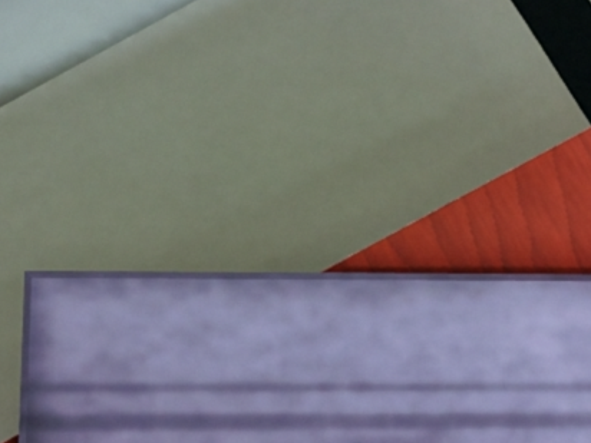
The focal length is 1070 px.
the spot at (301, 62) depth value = 0.257 meters.
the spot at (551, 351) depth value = 0.136 meters.
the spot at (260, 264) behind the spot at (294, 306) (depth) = 0.112 meters.
